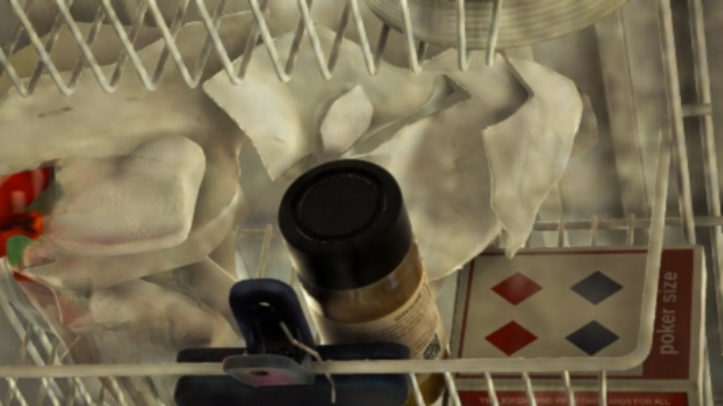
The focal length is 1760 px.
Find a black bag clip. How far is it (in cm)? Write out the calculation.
Pixel: (287, 338)
Edges: (186, 348), (399, 343)
Size in pixels = √((399 - 186)² + (348 - 343)²) = 213 px
True size ≈ 7.7 cm
Depth = focal length · true size / size in pixels = 1760 · 7.7 / 213 = 63.6 cm
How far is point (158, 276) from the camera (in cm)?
64.6
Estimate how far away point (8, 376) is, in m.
0.639
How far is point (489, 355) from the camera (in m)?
0.645
